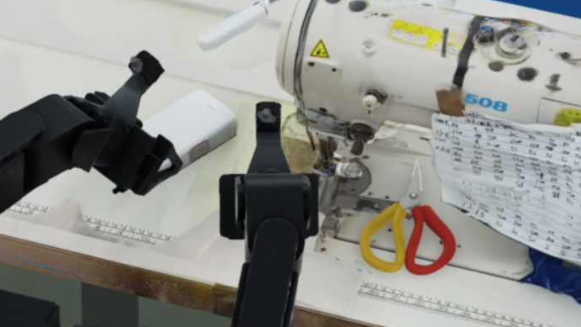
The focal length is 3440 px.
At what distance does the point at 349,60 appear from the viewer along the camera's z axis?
358.2 cm

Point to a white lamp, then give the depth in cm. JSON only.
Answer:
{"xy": [211, 44], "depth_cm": 370.2}

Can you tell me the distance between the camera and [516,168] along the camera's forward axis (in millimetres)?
3585

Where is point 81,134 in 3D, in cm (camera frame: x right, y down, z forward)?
(-21.8, -3.1, 359.4)

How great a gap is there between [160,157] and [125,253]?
0.360 feet

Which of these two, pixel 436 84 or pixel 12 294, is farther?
pixel 436 84

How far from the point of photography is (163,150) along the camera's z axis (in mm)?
3688

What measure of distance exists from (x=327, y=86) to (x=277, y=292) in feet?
0.999

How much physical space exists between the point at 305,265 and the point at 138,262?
17.7 cm

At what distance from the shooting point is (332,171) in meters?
3.778

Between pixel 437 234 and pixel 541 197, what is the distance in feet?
0.529

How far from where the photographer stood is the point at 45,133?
3575 mm

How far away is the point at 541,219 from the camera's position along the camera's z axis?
11.782 feet

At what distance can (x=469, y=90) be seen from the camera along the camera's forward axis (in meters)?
3.554

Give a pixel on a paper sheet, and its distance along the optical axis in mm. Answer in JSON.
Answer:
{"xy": [558, 206], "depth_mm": 3573}

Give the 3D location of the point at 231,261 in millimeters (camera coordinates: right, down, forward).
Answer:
(-63, 104, 3672)

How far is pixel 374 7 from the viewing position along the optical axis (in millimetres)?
3603

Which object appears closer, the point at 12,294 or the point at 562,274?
the point at 12,294
